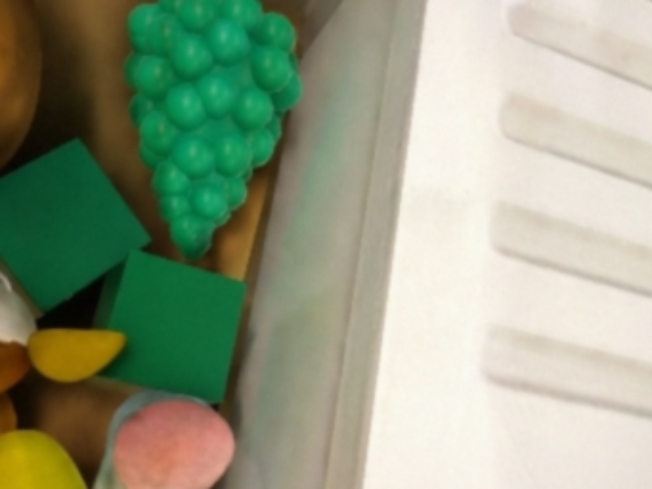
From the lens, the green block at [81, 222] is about one hundred forty millimetres away.
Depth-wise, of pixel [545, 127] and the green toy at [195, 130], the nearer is pixel [545, 127].
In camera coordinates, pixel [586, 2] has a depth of one hundred nine millimetres.
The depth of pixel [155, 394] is one hundred thirty-nine millimetres.
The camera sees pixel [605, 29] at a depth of one hundred ten millimetres.
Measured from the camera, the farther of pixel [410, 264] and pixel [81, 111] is pixel [81, 111].
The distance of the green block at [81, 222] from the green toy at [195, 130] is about thirty-seven millimetres.
